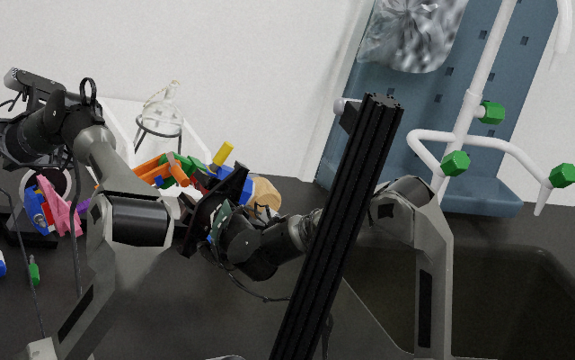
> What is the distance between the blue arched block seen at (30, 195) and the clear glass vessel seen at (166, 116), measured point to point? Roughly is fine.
0.4 m
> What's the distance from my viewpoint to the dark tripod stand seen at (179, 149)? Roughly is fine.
3.9 m
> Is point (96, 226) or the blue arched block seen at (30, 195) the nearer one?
point (96, 226)
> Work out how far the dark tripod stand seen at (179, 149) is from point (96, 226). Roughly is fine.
1.1 m
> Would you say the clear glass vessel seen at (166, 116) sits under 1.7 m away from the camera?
no
